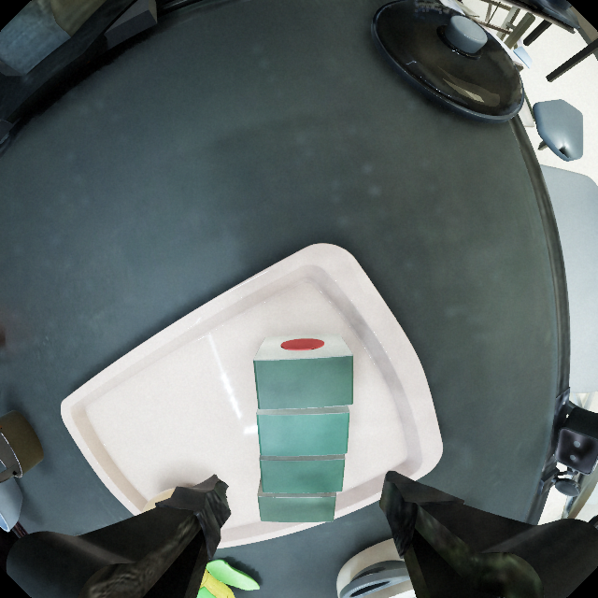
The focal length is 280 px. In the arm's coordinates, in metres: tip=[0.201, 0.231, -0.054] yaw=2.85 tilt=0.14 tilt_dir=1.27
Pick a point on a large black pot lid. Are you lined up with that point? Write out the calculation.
Large black pot lid: pixel (491, 81)
Going straight down, the gripper lands at: (305, 466)
Offset right in the image ~ 0.119 m
Offset up in the image ~ 0.206 m
Image right, in the arm's axes = (cos(yaw), sin(yaw)) = (cos(2.85), sin(2.85)) = (-0.958, 0.287)
Image up, in the arm's axes = (-sin(yaw), cos(yaw)) = (-0.287, -0.958)
Move = offset right * image right + offset up * image up = 0.119 * (-0.958, 0.287) + 0.206 * (-0.287, -0.958) = (-0.173, -0.163) m
Target = tip + move = (0.201, 0.231) + (-0.173, -0.163) = (0.028, 0.068) m
Distance to move = sqrt((-0.173)**2 + (-0.163)**2) = 0.238 m
Lined up (within 0.02 m)? 0.238 >= 0.02, so no
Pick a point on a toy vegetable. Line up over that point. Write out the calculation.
Toy vegetable: pixel (231, 575)
Going straight down, the gripper lands at: (305, 466)
Offset right in the image ~ -0.063 m
Offset up in the image ~ -0.181 m
Image right, in the arm's axes = (cos(yaw), sin(yaw)) = (cos(2.85), sin(2.85)) = (-0.958, 0.287)
Image up, in the arm's axes = (-sin(yaw), cos(yaw)) = (-0.287, -0.958)
Move = offset right * image right + offset up * image up = -0.063 * (-0.958, 0.287) + (-0.181) * (-0.287, -0.958) = (0.112, 0.155) m
Target = tip + move = (0.201, 0.231) + (0.112, 0.155) = (0.313, 0.386) m
Distance to move = sqrt(0.112**2 + 0.155**2) = 0.191 m
Lined up to begin with (within 0.02 m)? 0.191 >= 0.02, so no
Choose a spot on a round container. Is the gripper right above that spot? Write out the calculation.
Round container: pixel (24, 438)
Going straight down, the gripper lands at: (305, 466)
Offset right in the image ~ -0.238 m
Offset up in the image ~ -0.053 m, after correcting for the viewing angle (in raw pixels, the point is above the landing spot)
Image right, in the arm's axes = (cos(yaw), sin(yaw)) = (cos(2.85), sin(2.85)) = (-0.958, 0.287)
Image up, in the arm's axes = (-sin(yaw), cos(yaw)) = (-0.287, -0.958)
Move = offset right * image right + offset up * image up = -0.238 * (-0.958, 0.287) + (-0.053) * (-0.287, -0.958) = (0.243, -0.018) m
Target = tip + move = (0.201, 0.231) + (0.243, -0.018) = (0.444, 0.213) m
Distance to move = sqrt(0.243**2 + (-0.018)**2) = 0.244 m
Lined up (within 0.02 m)? 0.244 >= 0.02, so no
